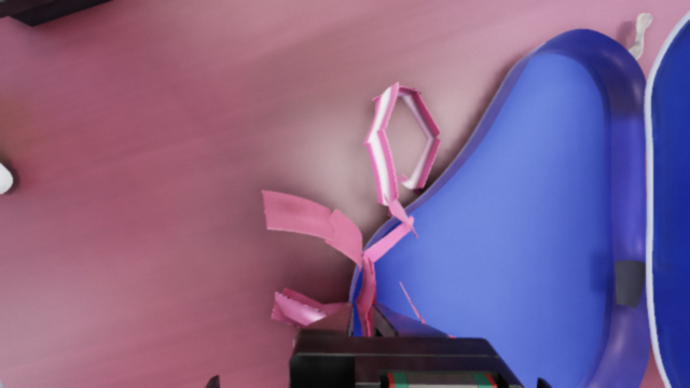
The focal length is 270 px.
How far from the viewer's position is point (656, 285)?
0.17 metres

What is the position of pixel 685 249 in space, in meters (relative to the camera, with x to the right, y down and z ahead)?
(0.196, 0.032, 0.153)

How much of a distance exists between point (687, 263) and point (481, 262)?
0.347ft

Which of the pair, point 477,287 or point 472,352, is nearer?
point 472,352

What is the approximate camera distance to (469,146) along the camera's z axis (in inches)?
6.91

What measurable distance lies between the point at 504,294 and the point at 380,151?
0.15 m

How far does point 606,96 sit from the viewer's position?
0.19 meters

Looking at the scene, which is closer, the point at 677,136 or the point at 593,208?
the point at 677,136

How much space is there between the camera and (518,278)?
197 mm

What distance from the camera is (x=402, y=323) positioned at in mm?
110

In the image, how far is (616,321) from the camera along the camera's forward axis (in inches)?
7.70

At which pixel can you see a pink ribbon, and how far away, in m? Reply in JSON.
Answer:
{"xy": [335, 224], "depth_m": 0.140}

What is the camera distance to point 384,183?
0.15 metres

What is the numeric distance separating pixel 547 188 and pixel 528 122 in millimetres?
50

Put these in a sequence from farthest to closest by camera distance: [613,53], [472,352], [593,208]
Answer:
[593,208] > [613,53] > [472,352]

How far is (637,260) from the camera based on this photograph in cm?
18.1

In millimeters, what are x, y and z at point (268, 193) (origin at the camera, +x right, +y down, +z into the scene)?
(-35, 0, 124)
